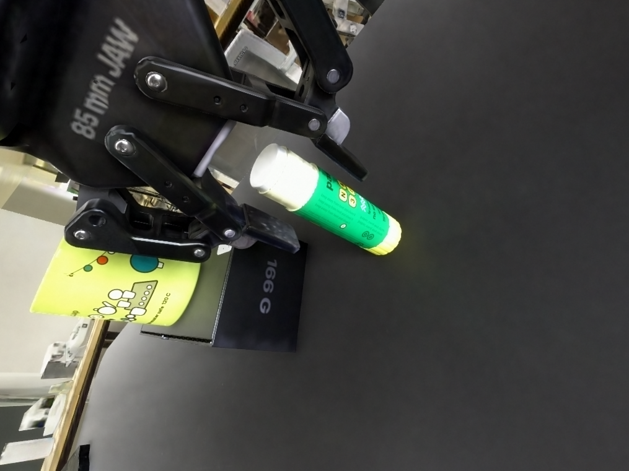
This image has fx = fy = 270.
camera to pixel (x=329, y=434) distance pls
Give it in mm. 179 millimeters.
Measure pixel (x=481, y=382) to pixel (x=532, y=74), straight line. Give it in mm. 180 millimeters.
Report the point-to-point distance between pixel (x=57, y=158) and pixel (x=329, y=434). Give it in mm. 208 millimeters.
